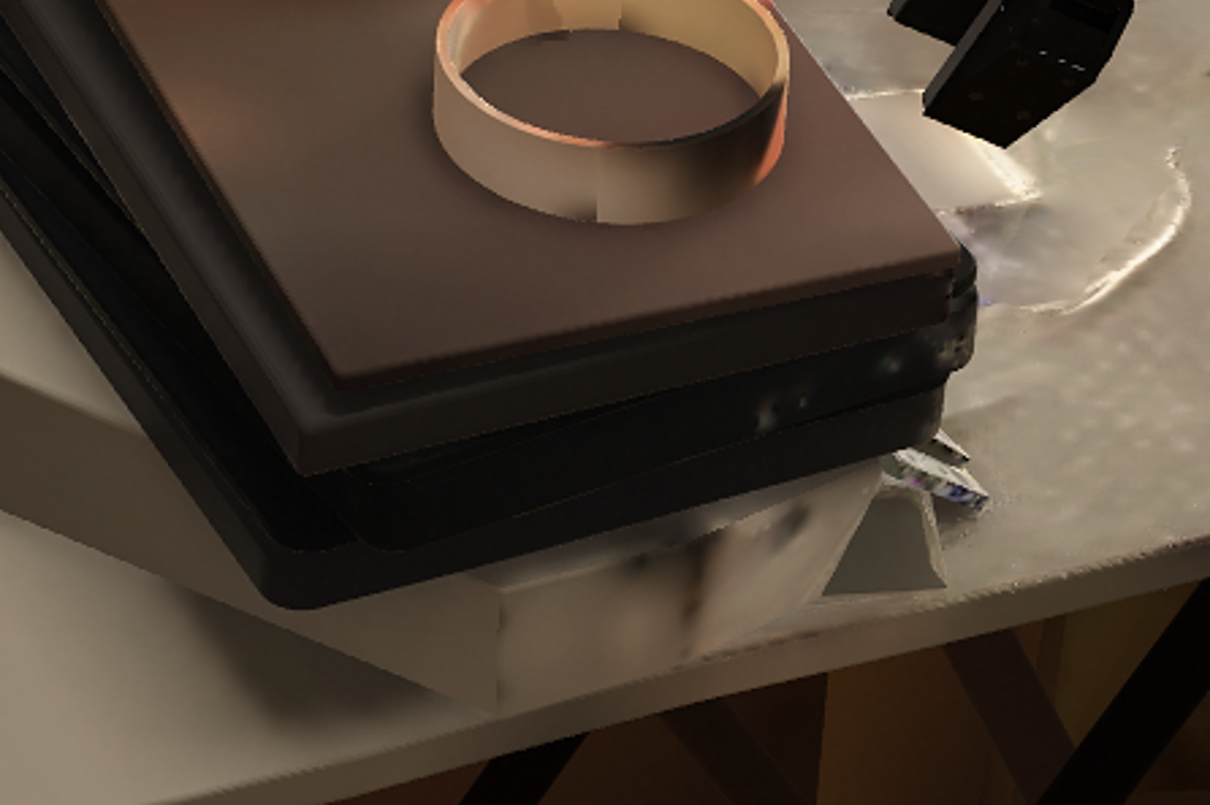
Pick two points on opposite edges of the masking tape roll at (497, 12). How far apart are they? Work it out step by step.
True span ~ 9.8 cm
Edges: (434, 88), (786, 88)
Span in the image = 786 - 434 = 352 px
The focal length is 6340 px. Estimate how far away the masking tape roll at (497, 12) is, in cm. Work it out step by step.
Depth = focal length * true span / span in the image = 6340 * 9.8 / 352 = 176.5 cm
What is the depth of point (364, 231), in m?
1.747
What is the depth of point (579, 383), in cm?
172.7
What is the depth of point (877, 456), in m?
1.822
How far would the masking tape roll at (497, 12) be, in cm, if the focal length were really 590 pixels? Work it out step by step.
Depth = focal length * true span / span in the image = 590 * 9.8 / 352 = 16.4 cm
